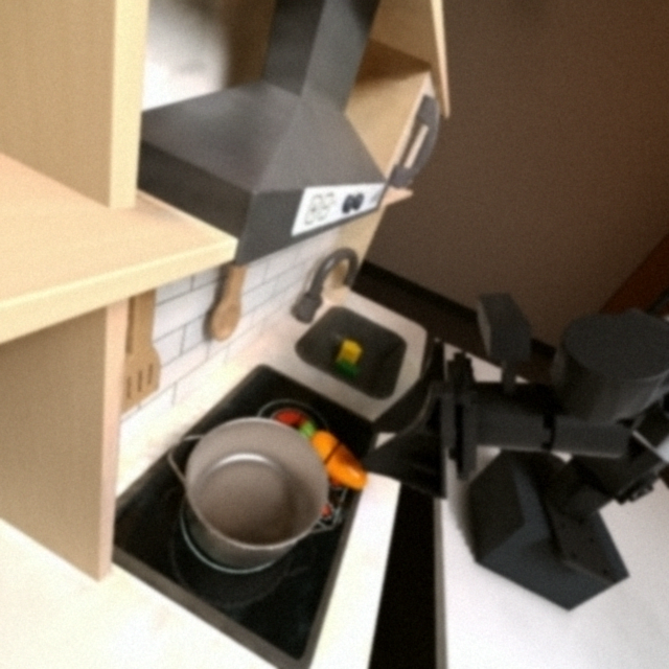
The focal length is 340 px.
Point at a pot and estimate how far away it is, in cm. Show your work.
Pixel: (251, 512)
Edges: (186, 515), (324, 464)
Apparent span = sqrt((324 - 186)**2 + (515 - 464)**2) = 147 px
Actual span ~ 12.1 cm
Depth = focal length * actual span / apparent span = 340 * 12.1 / 147 = 28.0 cm
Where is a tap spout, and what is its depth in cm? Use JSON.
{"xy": [348, 280], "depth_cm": 68.9}
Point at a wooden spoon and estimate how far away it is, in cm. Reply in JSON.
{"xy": [225, 318], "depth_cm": 34.9}
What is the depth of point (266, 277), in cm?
45.4
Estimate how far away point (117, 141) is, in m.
0.10
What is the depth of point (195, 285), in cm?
30.9
